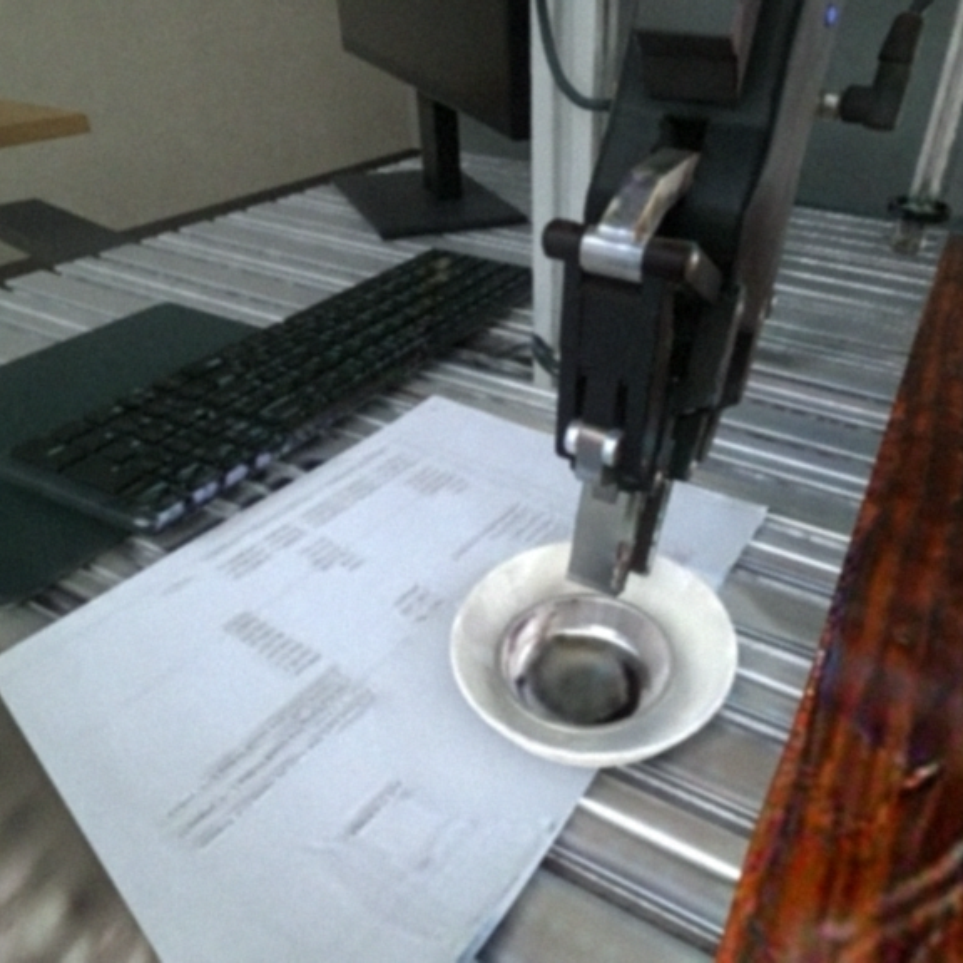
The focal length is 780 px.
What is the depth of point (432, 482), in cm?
39.6
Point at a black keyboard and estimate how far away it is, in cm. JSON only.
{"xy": [164, 465], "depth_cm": 37.5}
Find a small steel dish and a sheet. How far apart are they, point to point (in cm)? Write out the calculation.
Small steel dish: pixel (622, 664), depth ≈ 29.3 cm
Sheet: pixel (517, 885), depth ≈ 23.0 cm
Difference across the image ≈ 6.0 cm
Depth difference = 29.3 − 23.0 = 6.3 cm
Total distance = √(difference across the image² + depth difference²) = √(6.0² + 6.3²) = 8.7 cm
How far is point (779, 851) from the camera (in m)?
0.243
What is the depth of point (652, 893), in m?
0.232
